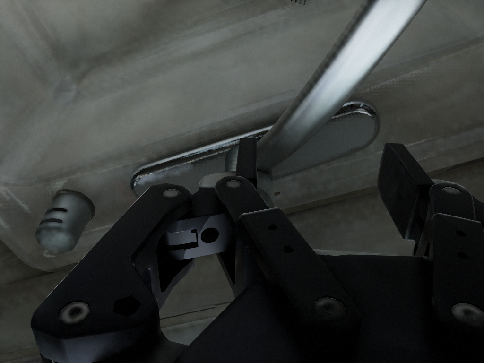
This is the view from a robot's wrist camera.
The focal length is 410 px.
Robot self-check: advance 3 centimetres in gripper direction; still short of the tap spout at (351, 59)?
Yes

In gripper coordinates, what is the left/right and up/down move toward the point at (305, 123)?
Right: 0.7 centimetres / down: 1.8 centimetres

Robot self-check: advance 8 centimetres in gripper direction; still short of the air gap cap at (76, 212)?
Yes

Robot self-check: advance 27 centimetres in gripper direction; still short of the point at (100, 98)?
Yes

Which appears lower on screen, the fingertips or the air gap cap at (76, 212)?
The air gap cap at (76, 212)

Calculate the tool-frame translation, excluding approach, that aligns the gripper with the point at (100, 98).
Left: 22.6 centimetres / down: 8.3 centimetres

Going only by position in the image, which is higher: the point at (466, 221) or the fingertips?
The fingertips

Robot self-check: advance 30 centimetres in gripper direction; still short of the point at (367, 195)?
No

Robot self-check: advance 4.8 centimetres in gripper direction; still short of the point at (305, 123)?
Yes

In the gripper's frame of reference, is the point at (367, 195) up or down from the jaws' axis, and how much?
Down: 15.2 centimetres

